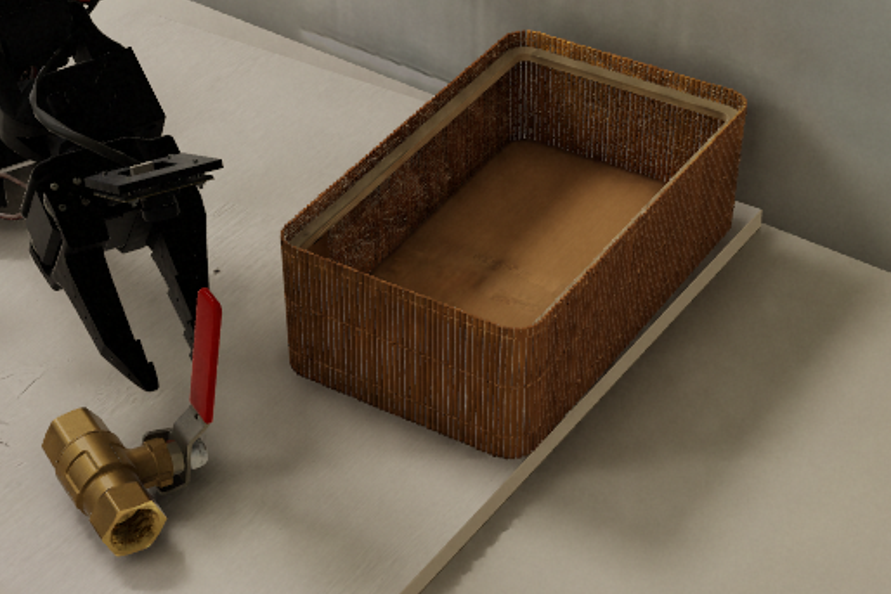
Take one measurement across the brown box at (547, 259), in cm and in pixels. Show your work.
Real span ≈ 13.9 cm
Opposite edges: (397, 126), (635, 337)
Span in the image = √((635 − 397)² + (337 − 126)²) = 318 px
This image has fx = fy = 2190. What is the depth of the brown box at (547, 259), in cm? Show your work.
Distance from the camera = focal length × real span ÷ span in the image = 2190 × 13.9 ÷ 318 = 95.7 cm
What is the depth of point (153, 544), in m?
0.864
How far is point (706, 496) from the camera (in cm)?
87.8
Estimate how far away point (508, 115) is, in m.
1.056
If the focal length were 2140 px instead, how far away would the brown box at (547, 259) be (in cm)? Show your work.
Distance from the camera = focal length × real span ÷ span in the image = 2140 × 13.9 ÷ 318 = 93.5 cm
